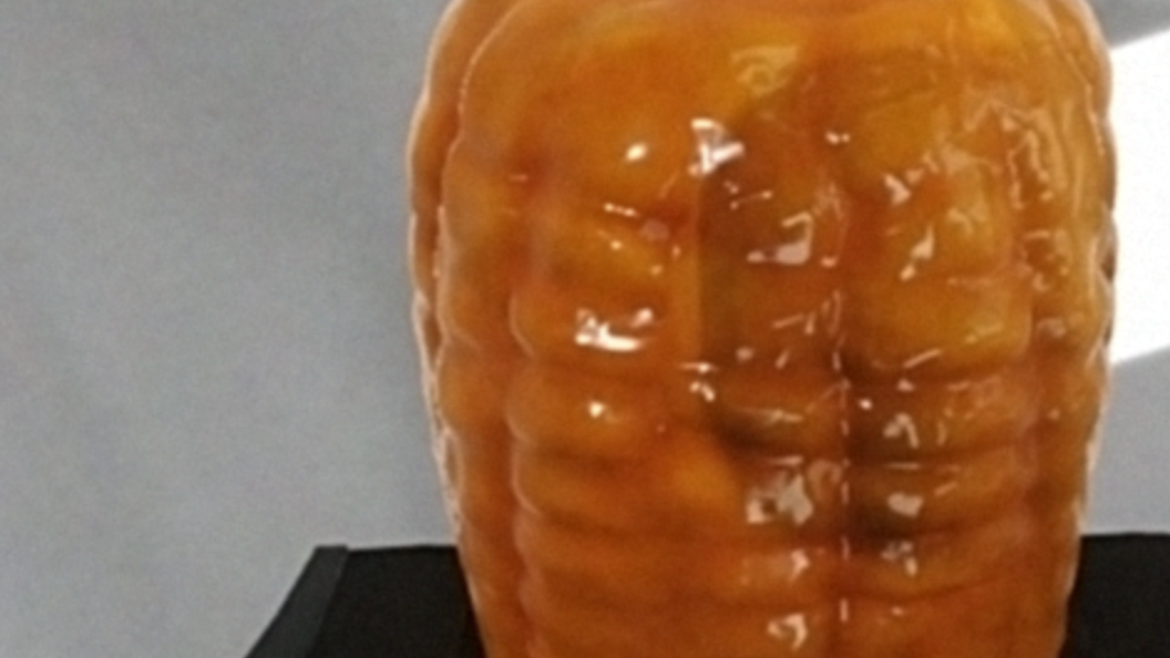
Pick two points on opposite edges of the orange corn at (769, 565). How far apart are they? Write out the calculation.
True span ~ 3.5 cm
Endpoints: (464, 573), (1077, 558)
Apparent span = sqrt((1077 - 464)**2 + (573 - 558)**2) = 613 px
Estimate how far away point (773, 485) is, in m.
0.078
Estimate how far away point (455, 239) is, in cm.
8.3
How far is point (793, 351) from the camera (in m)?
0.076
